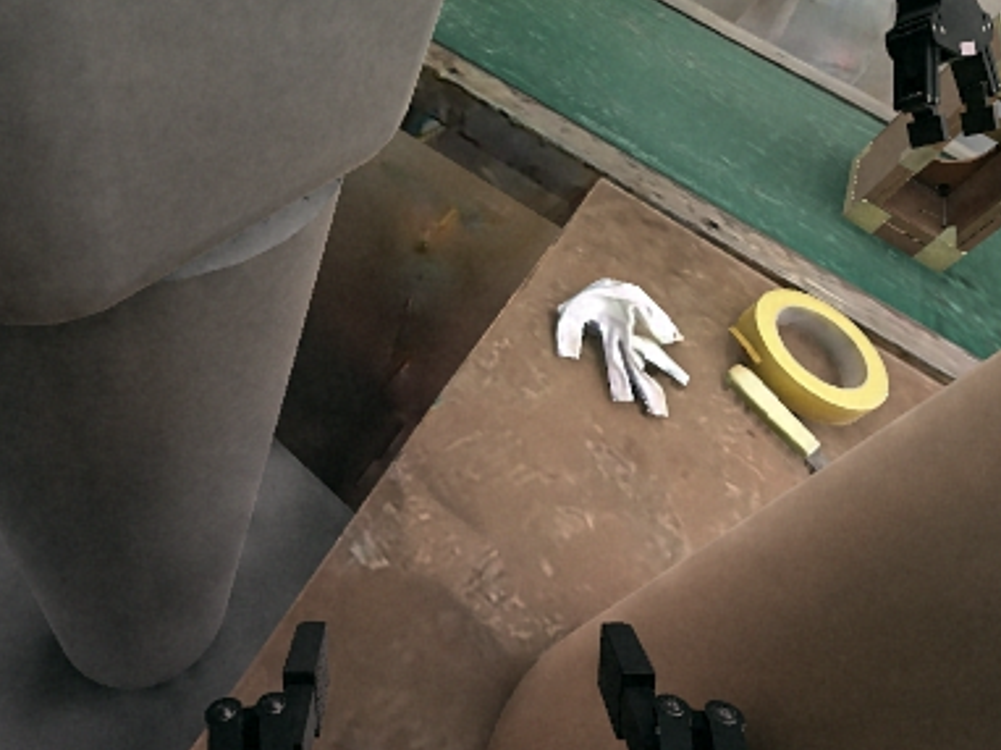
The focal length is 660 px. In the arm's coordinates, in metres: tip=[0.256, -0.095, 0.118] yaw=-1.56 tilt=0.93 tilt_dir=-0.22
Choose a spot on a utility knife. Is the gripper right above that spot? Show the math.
Utility knife: at (779, 418)
Going straight down, the gripper lands at: (337, 733)
Gap right in the image ≈ 0.300 m
Gap up in the image ≈ 0.200 m
Image right, in the arm's axes = (cos(yaw), sin(yaw)) = (cos(-1.56), sin(-1.56)) = (0.011, -1.000)
Image up, in the arm's axes = (-sin(yaw), cos(yaw)) = (1.000, 0.011)
Move = gap right × image right + gap up × image up = 0.300 × (0.011, -1.000) + 0.200 × (1.000, 0.011) = (0.203, -0.298) m
Goal = tip + move = (0.256, -0.095) + (0.203, -0.298) = (0.459, -0.393) m
Length of the move = √(0.203² + (-0.298)²) = 0.361 m
Lined up (within 0.02 m)? 0.361 ≥ 0.02, so no
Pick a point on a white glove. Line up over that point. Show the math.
White glove: at (609, 310)
Going straight down, the gripper lands at: (337, 733)
Gap right in the image ≈ 0.176 m
Gap up in the image ≈ 0.265 m
Image right, in the arm's axes = (cos(yaw), sin(yaw)) = (cos(-1.56), sin(-1.56)) = (0.011, -1.000)
Image up, in the arm's axes = (-sin(yaw), cos(yaw)) = (1.000, 0.011)
Move = gap right × image right + gap up × image up = 0.176 × (0.011, -1.000) + 0.265 × (1.000, 0.011) = (0.267, -0.173) m
Goal = tip + move = (0.256, -0.095) + (0.267, -0.173) = (0.523, -0.268) m
Length of the move = √(0.267² + (-0.173)²) = 0.318 m
Lined up already (within 0.02 m)? 0.318 ≥ 0.02, so no
